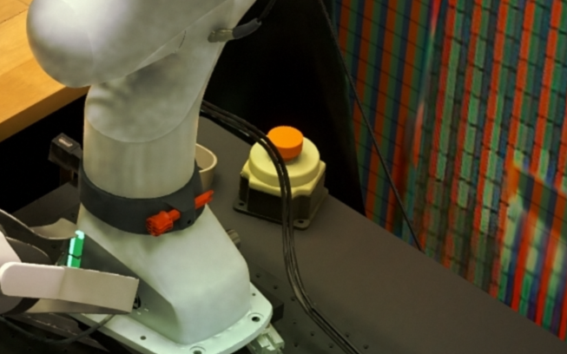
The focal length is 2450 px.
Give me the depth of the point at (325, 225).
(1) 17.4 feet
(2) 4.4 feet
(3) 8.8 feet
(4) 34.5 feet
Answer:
3
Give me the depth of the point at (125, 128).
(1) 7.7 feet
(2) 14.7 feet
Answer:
1
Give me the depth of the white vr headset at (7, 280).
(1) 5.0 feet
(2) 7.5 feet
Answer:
2
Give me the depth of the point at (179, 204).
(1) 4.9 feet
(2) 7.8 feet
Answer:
2
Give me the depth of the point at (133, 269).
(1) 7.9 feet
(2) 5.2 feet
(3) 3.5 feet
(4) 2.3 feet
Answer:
1
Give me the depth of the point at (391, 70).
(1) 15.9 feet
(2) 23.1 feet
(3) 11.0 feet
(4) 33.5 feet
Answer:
3
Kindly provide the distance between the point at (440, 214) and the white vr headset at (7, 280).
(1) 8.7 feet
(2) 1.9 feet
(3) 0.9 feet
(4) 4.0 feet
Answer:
4
